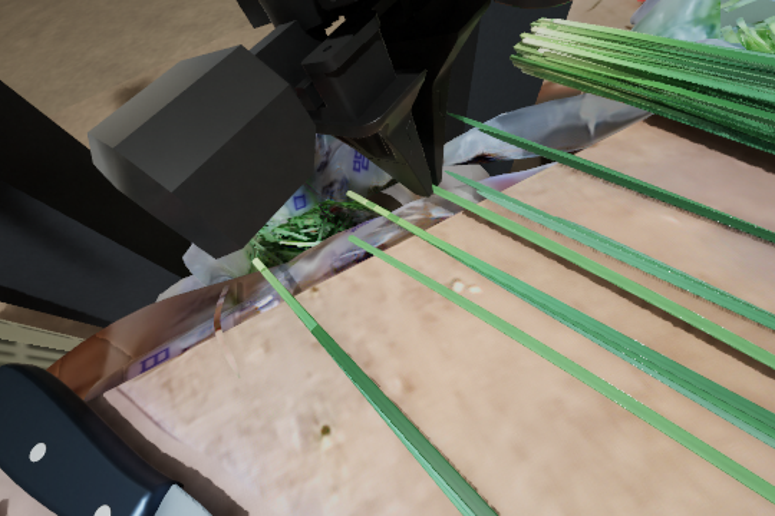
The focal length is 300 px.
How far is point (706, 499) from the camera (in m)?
0.107
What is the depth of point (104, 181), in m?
0.384
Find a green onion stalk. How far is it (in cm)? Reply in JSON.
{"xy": [639, 354], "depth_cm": 12.7}
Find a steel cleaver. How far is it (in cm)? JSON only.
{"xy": [73, 446], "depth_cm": 12.2}
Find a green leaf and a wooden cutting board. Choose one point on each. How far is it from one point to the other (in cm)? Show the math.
Green leaf: at (505, 224), depth ≈ 14.9 cm
Wooden cutting board: at (494, 392), depth ≈ 12.9 cm
Offset across the image ≈ 7.5 cm
Depth offset = 14.9 - 12.9 = 2.0 cm
Total distance = sqrt(offset across the image^2 + depth offset^2) = sqrt(7.5^2 + 2.0^2) = 7.8 cm
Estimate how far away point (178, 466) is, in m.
0.130
